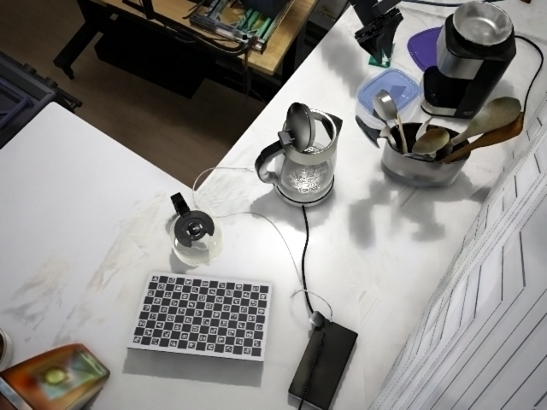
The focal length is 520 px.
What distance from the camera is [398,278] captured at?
1261 mm

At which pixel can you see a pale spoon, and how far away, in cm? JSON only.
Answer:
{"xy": [502, 112], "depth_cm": 115.1}

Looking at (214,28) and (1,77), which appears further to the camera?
(214,28)

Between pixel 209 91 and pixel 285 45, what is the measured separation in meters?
0.880

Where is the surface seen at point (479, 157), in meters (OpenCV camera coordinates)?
(0.553, -0.128, 1.405)

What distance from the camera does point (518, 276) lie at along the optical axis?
1.948 ft

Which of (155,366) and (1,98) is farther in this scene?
(1,98)

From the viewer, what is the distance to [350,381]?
3.808 feet

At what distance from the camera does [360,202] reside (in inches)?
53.03

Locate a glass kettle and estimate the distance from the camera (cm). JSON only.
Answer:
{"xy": [307, 156], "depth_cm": 114.3}

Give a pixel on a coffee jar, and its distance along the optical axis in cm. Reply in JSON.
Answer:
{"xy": [187, 235], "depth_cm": 120.4}

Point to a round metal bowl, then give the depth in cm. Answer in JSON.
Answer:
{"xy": [476, 20], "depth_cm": 127.9}

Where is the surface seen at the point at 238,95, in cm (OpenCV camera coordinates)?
(-17.3, -54.8, 260.2)

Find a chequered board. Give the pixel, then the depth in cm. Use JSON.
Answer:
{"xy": [168, 307], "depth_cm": 118.9}

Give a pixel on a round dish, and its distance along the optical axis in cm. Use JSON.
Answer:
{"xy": [6, 352], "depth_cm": 113.8}

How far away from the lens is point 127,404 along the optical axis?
113.7 centimetres

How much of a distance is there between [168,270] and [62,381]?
1.117 feet

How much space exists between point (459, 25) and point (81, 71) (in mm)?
2007

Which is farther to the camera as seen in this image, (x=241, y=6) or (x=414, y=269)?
(x=241, y=6)

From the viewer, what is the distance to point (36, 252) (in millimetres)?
1283

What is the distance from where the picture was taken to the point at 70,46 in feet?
8.234

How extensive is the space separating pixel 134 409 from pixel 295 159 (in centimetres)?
65.0

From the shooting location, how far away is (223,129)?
99.09 inches
